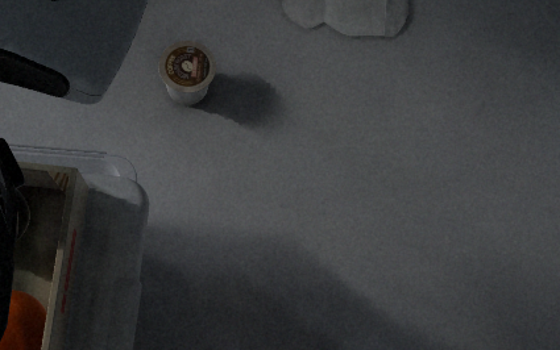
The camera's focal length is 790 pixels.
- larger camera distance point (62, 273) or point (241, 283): Point (241, 283)
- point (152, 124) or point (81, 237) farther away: Point (152, 124)
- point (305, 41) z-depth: 75.9 cm
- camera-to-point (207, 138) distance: 71.8 cm
